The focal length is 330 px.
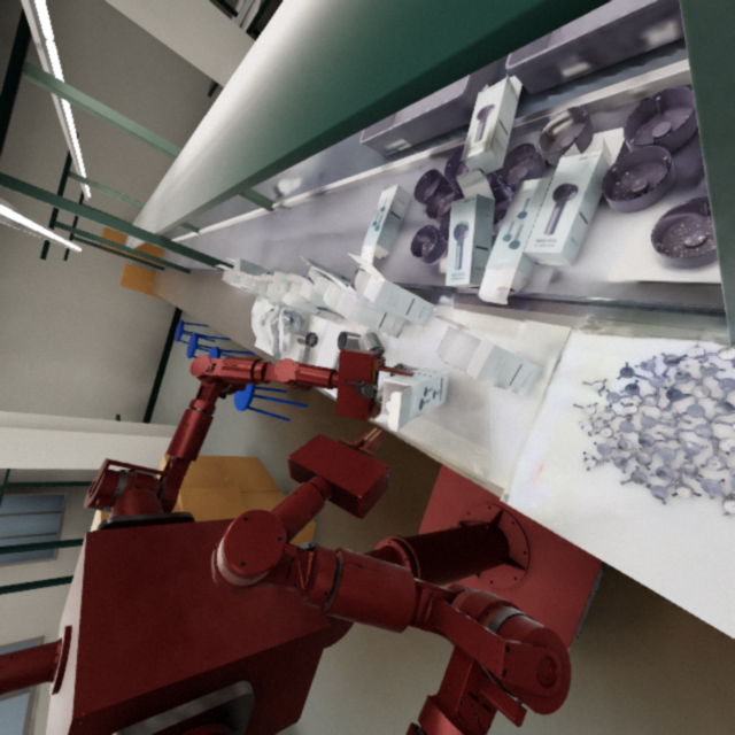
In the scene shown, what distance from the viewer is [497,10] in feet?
0.654

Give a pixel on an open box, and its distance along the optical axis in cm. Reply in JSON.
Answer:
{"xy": [470, 357], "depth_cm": 59.6}

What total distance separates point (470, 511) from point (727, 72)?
1.251m

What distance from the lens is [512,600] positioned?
1040mm

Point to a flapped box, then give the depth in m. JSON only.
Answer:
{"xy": [505, 248], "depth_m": 0.666}

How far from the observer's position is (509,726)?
1.176m

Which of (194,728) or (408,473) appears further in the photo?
(408,473)

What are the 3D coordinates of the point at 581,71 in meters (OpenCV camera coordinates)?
(0.426, -0.588, 0.664)

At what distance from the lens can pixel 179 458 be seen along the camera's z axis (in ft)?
2.731

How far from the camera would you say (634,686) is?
0.968 meters

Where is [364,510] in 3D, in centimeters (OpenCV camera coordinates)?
(-0.4, 19.8, 46.2)

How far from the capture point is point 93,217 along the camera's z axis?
1.389 metres

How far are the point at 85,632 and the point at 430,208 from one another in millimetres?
1021

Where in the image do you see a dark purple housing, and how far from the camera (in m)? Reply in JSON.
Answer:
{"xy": [629, 186], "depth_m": 0.568}

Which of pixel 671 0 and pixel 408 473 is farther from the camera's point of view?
pixel 408 473

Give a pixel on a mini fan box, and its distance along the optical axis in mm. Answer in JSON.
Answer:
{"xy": [351, 304], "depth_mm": 790}

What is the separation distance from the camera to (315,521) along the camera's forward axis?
2226mm

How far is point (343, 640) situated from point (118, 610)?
6.052 feet

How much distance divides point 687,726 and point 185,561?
1.347 meters

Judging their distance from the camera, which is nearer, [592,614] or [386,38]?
[386,38]

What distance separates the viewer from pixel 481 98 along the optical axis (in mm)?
758
